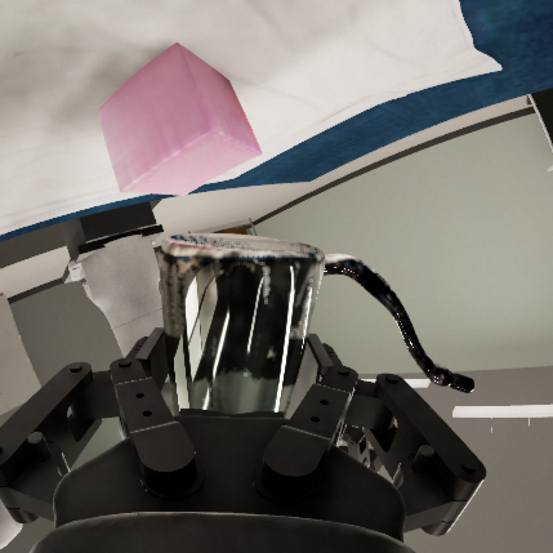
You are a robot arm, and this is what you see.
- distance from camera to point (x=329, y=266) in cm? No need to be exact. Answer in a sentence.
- The camera is 12 cm from point (x=329, y=266).
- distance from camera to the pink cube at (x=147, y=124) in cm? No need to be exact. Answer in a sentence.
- The camera is 16 cm from the pink cube at (x=147, y=124).
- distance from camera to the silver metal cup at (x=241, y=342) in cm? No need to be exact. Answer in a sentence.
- The camera is 11 cm from the silver metal cup at (x=241, y=342).
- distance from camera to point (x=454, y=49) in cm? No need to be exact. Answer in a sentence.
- The camera is 22 cm from point (x=454, y=49).
